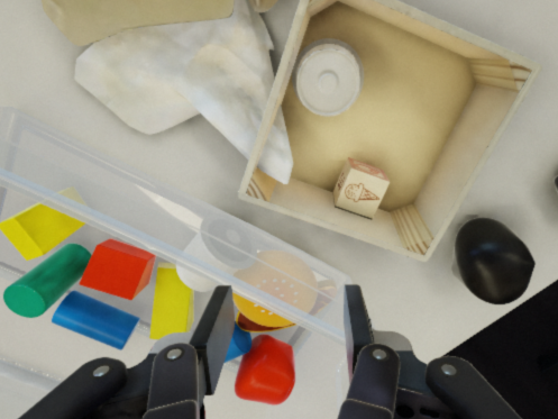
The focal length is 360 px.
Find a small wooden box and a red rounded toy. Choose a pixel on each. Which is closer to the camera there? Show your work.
Small wooden box: at (415, 115), depth ~ 25.9 cm
Red rounded toy: at (273, 366), depth ~ 30.1 cm
Compare the depths: 25.9 < 30.1
Closer: small wooden box
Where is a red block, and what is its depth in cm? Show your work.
Location: (122, 274)
Opposite edges: (110, 294), (126, 244)
Size in the image = sqrt((126 - 110)**2 + (294 - 244)**2) = 52 px
Real size ~ 4.0 cm
Depth = focal length * real size / size in the image = 360 * 4.0 / 52 = 27.7 cm
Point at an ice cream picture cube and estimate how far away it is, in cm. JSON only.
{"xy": [355, 184], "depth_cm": 24.9}
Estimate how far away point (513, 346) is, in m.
1.333
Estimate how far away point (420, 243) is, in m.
0.235
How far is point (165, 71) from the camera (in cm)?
22.3
